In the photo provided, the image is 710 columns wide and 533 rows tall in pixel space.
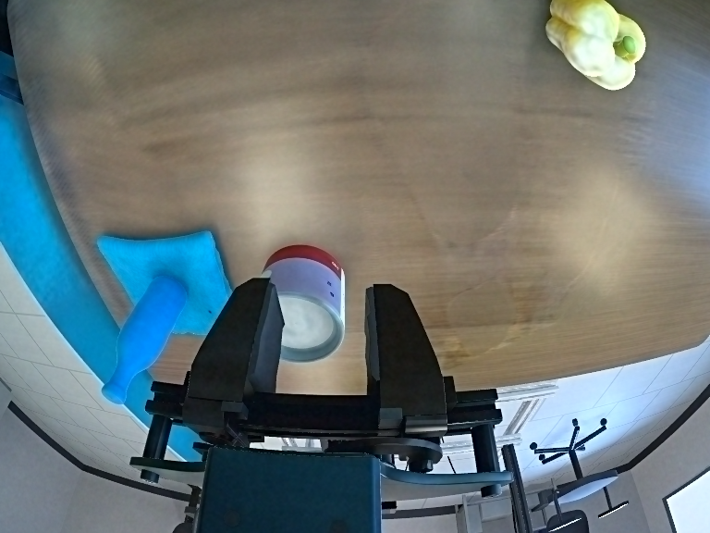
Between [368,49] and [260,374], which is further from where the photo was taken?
[368,49]

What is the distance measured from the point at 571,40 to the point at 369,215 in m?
0.167

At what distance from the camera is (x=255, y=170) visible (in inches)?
8.39

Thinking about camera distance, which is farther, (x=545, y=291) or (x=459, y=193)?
(x=545, y=291)

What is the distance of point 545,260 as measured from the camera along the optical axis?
0.828 feet

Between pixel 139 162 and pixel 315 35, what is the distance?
0.148 metres

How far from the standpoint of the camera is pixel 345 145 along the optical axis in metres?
0.204

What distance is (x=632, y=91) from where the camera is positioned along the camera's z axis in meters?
0.165

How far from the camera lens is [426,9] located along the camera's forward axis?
0.153m

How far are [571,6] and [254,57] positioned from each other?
0.586ft

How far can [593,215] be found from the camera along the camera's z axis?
0.741 ft

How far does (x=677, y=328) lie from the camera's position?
1.027 feet

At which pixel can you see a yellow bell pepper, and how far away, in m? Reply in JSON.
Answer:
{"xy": [605, 42], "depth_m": 0.116}

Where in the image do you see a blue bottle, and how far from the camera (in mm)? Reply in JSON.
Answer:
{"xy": [163, 298], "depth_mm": 229}

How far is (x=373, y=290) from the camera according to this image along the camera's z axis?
0.109 metres

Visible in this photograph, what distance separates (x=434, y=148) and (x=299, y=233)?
0.108m

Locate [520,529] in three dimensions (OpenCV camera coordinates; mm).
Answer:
(272, 431, 409)

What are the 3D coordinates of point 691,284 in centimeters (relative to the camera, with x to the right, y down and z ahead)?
(39.1, 2.1, 26.8)

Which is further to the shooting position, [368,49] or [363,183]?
[363,183]
